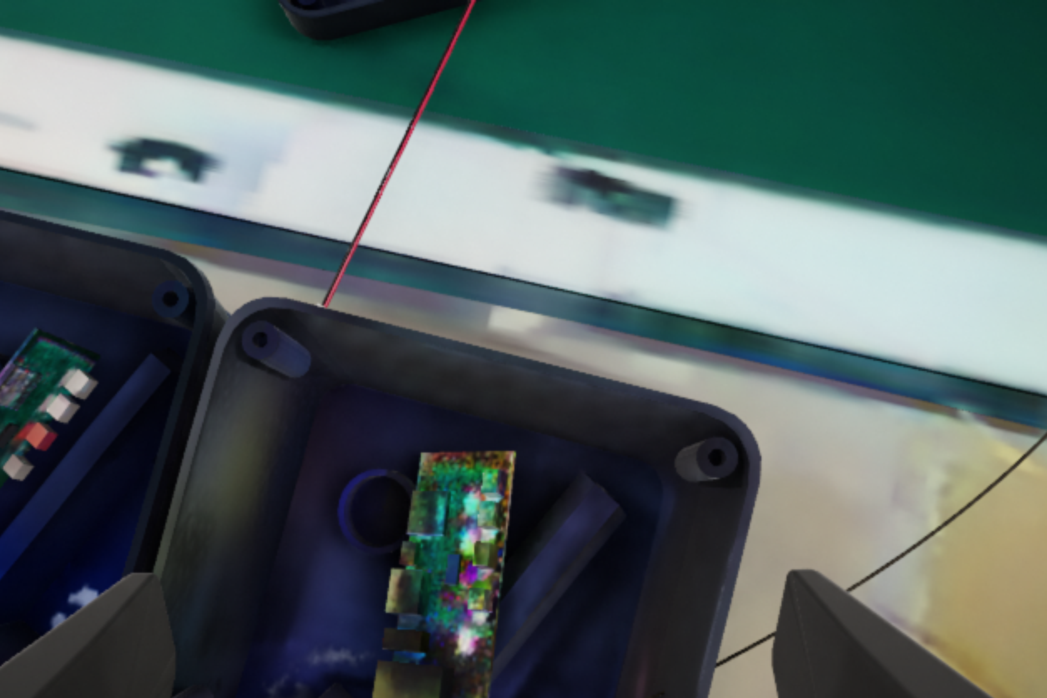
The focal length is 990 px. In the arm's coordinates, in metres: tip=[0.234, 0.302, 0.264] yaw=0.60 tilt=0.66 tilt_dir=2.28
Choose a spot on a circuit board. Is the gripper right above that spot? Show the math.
Circuit board: at (468, 530)
Going straight down, the gripper lands at: (533, 530)
Gap right in the picture ~ -0.020 m
Gap up in the picture ~ 0.001 m
Picture right, in the arm's axes = (cos(yaw), sin(yaw)) = (cos(0.60), sin(0.60)) = (0.825, 0.565)
Picture up, in the arm's axes = (-sin(yaw), cos(yaw)) = (-0.565, 0.825)
Move = gap right * picture right + gap up * picture up = -0.020 * (0.825, 0.565) + 0.001 * (-0.565, 0.825) = (-0.017, -0.010) m
Target = tip + move = (0.234, 0.302) + (-0.017, -0.010) = (0.217, 0.292) m
Distance to move = sqrt((-0.017)**2 + (-0.010)**2) = 0.01972 m
Lined up (within 0.02 m)? 0.01972 < 0.02, so yes
